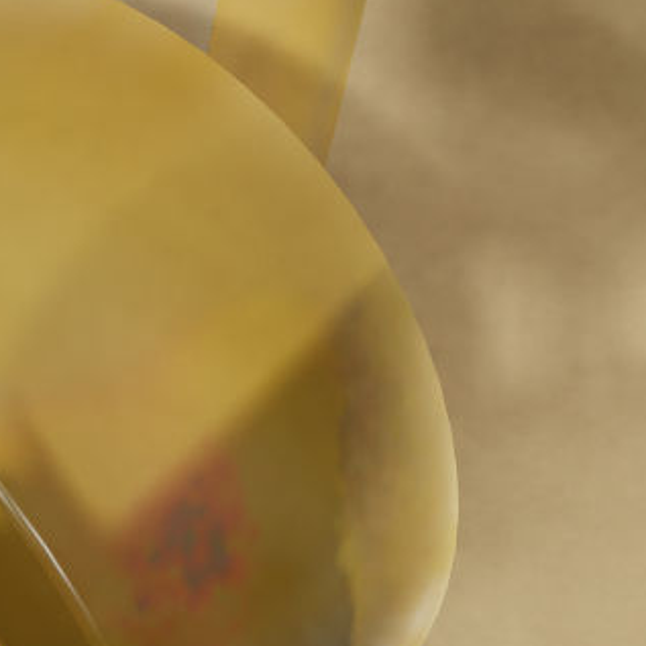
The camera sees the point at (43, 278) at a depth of 95 millimetres.
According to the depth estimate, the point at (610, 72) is 178 millimetres from the camera.
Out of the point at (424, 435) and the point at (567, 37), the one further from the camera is the point at (567, 37).
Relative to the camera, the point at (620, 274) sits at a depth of 198 millimetres.
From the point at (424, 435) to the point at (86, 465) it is 40 millimetres.
